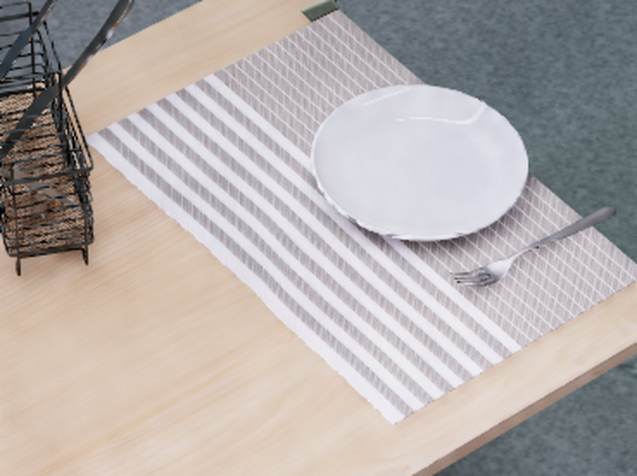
Estimate the white round plate located at (466, 162)'s real width, not how big it looks in the image.
~20 centimeters

I need the actual distance from the white round plate located at (466, 162) to the black wire cutlery holder located at (50, 78), not the on-screen one.
~39 centimeters

Find the real distance, not the image one, between the silver fork located at (503, 269) and the table knife located at (100, 37).
~42 centimeters

